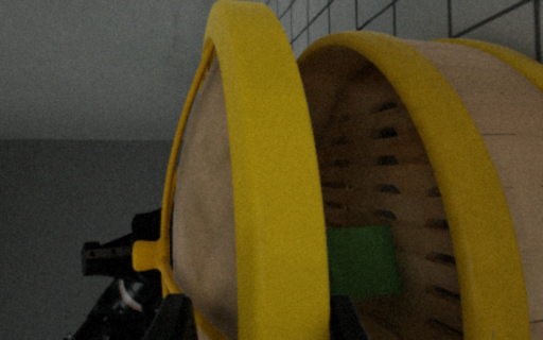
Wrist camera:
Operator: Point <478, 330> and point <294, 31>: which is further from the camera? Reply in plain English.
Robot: Point <294, 31> is further away.
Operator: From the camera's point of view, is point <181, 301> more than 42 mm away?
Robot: Yes.
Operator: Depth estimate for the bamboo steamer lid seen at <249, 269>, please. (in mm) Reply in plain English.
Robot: About 93 mm.
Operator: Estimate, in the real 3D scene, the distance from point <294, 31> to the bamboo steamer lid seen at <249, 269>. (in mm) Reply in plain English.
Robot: Somewhere around 372 mm.
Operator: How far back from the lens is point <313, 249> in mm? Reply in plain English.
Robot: About 93 mm.
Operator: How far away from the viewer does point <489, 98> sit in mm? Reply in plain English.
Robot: Roughly 131 mm from the viewpoint.
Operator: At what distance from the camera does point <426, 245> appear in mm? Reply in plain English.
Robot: Roughly 179 mm from the viewpoint.
